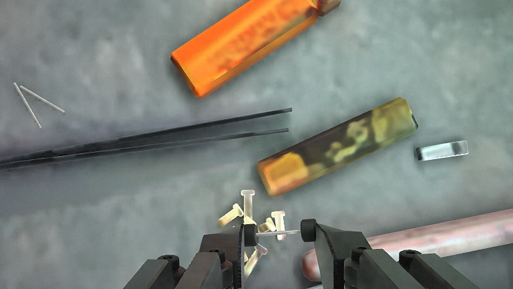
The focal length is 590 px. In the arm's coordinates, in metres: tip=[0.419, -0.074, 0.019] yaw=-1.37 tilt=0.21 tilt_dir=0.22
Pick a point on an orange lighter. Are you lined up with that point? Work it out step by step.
Orange lighter: at (228, 41)
Spot straight below the gripper: (275, 223)
Error right in the image ~ -0.020 m
Error up in the image ~ 0.084 m
Image right, in the arm's axes = (cos(yaw), sin(yaw)) = (cos(-1.37), sin(-1.37)) = (0.199, -0.980)
Image up, in the arm's axes = (-sin(yaw), cos(yaw)) = (0.980, 0.199)
Move = error right * image right + error up * image up = -0.020 * (0.199, -0.980) + 0.084 * (0.980, 0.199) = (0.078, 0.036) m
New position = tip + move = (0.419, -0.074) + (0.078, 0.036) = (0.497, -0.038) m
Distance to move = sqrt(0.078**2 + 0.036**2) = 0.086 m
Lined up (within 0.02 m)? 0.086 >= 0.02, so no
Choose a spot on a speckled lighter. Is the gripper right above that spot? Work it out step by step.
Speckled lighter: at (403, 124)
Spot straight below the gripper: (275, 223)
Error right in the image ~ 0.059 m
Error up in the image ~ 0.043 m
Image right, in the arm's axes = (cos(yaw), sin(yaw)) = (cos(-1.37), sin(-1.37)) = (0.199, -0.980)
Image up, in the arm's axes = (-sin(yaw), cos(yaw)) = (0.980, 0.199)
Move = error right * image right + error up * image up = 0.059 * (0.199, -0.980) + 0.043 * (0.980, 0.199) = (0.054, -0.049) m
New position = tip + move = (0.419, -0.074) + (0.054, -0.049) = (0.473, -0.123) m
Distance to move = sqrt(0.054**2 + (-0.049)**2) = 0.073 m
Lined up (within 0.02 m)? 0.073 >= 0.02, so no
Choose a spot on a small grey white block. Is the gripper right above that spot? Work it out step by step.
Small grey white block: at (438, 150)
Spot straight below the gripper: (275, 223)
Error right in the image ~ 0.076 m
Error up in the image ~ 0.032 m
Image right, in the arm's axes = (cos(yaw), sin(yaw)) = (cos(-1.37), sin(-1.37)) = (0.199, -0.980)
Image up, in the arm's axes = (-sin(yaw), cos(yaw)) = (0.980, 0.199)
Move = error right * image right + error up * image up = 0.076 * (0.199, -0.980) + 0.032 * (0.980, 0.199) = (0.046, -0.068) m
New position = tip + move = (0.419, -0.074) + (0.046, -0.068) = (0.465, -0.142) m
Distance to move = sqrt(0.046**2 + (-0.068)**2) = 0.082 m
Lined up (within 0.02 m)? 0.082 >= 0.02, so no
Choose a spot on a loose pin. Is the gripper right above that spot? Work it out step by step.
Loose pin: at (15, 84)
Spot straight below the gripper: (275, 223)
Error right in the image ~ -0.119 m
Error up in the image ~ 0.067 m
Image right, in the arm's axes = (cos(yaw), sin(yaw)) = (cos(-1.37), sin(-1.37)) = (0.199, -0.980)
Image up, in the arm's axes = (-sin(yaw), cos(yaw)) = (0.980, 0.199)
Move = error right * image right + error up * image up = -0.119 * (0.199, -0.980) + 0.067 * (0.980, 0.199) = (0.042, 0.130) m
New position = tip + move = (0.419, -0.074) + (0.042, 0.130) = (0.461, 0.056) m
Distance to move = sqrt(0.042**2 + 0.130**2) = 0.137 m
Lined up (within 0.02 m)? 0.137 >= 0.02, so no
